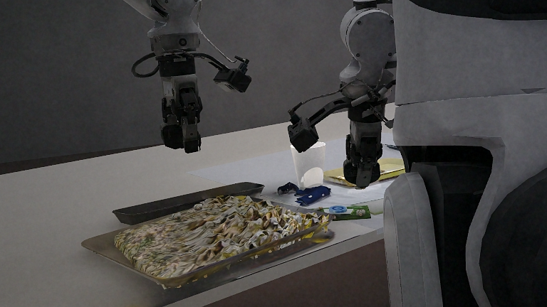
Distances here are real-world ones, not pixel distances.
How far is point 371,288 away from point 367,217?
150.0cm

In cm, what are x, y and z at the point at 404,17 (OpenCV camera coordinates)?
(12.4, -12.9, 54.8)

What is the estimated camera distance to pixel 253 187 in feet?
3.62

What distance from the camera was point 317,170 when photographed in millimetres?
1116

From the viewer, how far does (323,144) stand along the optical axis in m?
1.14

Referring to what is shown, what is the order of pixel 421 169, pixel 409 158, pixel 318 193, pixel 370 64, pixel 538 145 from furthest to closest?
pixel 318 193, pixel 370 64, pixel 409 158, pixel 421 169, pixel 538 145

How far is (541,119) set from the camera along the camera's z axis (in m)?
0.45

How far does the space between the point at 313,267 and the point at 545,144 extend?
2.19 m

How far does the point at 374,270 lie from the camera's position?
2499 mm

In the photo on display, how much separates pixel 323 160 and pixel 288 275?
148.5 cm

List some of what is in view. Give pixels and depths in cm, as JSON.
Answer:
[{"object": "large grey tray", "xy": [97, 245], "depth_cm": 86.0}]

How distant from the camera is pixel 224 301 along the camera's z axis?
230.7 centimetres

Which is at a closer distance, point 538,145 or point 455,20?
point 538,145

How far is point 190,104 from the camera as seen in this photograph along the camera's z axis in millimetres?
900

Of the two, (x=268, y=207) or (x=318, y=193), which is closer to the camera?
(x=268, y=207)

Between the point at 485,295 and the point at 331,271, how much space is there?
2.12 m

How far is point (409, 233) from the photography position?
1.722 ft

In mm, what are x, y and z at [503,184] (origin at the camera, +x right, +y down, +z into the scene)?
(178, 24, 449)
